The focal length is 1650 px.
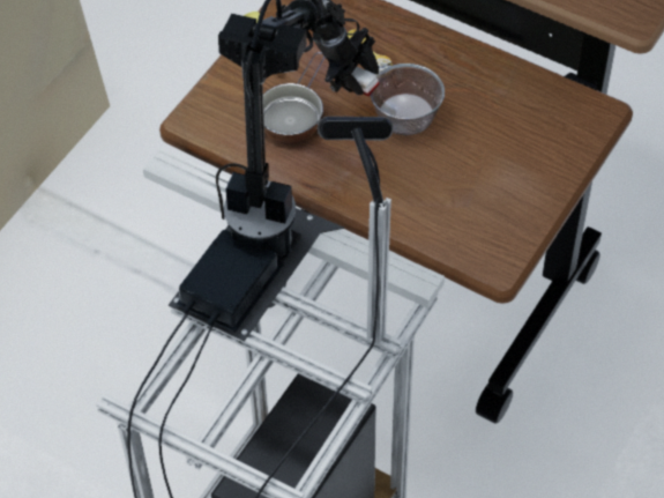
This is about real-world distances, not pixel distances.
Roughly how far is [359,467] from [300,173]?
0.450 meters

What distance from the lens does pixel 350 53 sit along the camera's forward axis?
240.6 centimetres

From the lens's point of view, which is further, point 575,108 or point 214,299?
point 575,108

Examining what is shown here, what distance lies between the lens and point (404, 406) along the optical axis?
2.445 metres

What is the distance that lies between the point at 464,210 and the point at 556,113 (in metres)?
0.235

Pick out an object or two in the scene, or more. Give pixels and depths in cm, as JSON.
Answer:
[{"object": "silver metal container", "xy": [283, 113], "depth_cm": 254.1}]

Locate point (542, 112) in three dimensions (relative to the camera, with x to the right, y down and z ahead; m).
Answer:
(0.321, -0.208, 2.537)

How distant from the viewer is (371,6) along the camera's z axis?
267.1 centimetres

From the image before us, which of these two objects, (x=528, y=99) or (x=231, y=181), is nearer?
(x=231, y=181)

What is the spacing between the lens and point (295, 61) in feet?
6.817

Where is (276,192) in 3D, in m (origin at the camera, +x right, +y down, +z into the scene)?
(-0.076, -0.077, 2.257)

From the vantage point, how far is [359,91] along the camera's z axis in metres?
2.444

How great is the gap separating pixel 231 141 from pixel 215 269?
303mm

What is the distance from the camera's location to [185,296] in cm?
227.0

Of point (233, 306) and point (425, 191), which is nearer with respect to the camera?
point (233, 306)

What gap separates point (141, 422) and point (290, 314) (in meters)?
0.271

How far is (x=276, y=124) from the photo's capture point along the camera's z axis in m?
2.529

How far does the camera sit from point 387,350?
2273 mm
